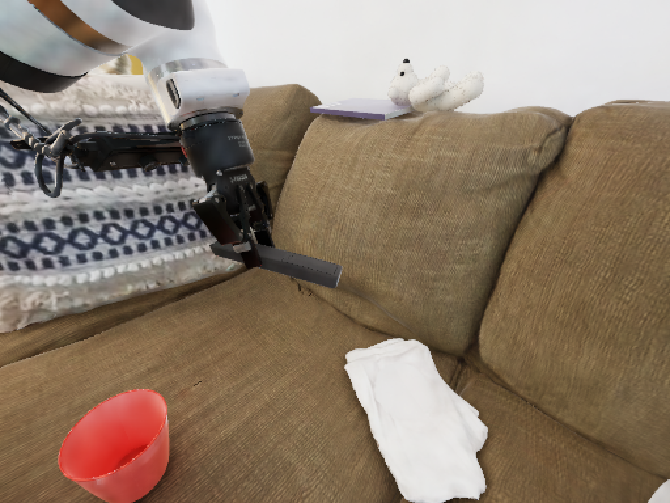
the red cup at (136,427) distance from lens:
28.3 cm
nearer item, the white folded cloth at (395,379) vs the white teddy bear at (449,93):
the white folded cloth
the purple book at (387,108) distance from lens:
53.9 cm
measured distance the red cup at (136,427) to the point at (401,21):
96.6 cm
depth to the point at (401,21):
66.0 cm
3D dist the white teddy bear at (449,93) to the purple book at (387,108):
12.0 cm
lens-to-point at (25,11) distance:
17.3 cm
the point at (130,410) distance from viewpoint:
27.3 cm
